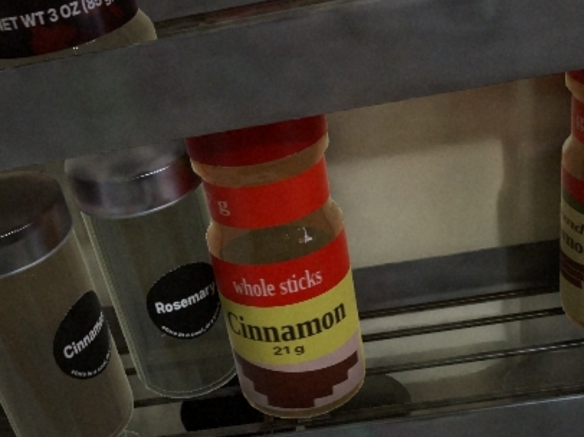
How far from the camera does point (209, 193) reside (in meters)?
0.256

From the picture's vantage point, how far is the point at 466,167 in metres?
0.310

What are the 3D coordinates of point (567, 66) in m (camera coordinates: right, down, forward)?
(0.064, -0.035, 0.200)

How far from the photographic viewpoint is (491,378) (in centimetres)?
36.0

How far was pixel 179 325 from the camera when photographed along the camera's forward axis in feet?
0.926

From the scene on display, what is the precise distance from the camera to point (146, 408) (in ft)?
1.194

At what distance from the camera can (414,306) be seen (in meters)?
0.329

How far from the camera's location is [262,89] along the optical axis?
20.1cm

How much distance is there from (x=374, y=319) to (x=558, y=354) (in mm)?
74

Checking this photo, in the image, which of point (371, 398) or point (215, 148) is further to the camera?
point (371, 398)

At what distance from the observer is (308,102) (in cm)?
20.3

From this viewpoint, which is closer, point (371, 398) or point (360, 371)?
point (360, 371)

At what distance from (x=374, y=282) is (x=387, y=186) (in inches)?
1.60

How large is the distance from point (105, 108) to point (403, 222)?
15.0 centimetres

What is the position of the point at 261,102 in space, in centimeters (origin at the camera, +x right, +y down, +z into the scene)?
(-0.7, -2.8, 20.2)

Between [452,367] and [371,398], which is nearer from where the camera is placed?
[371,398]

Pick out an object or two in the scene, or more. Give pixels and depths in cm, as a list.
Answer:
- cinnamon jar (75,397): 26.9 cm
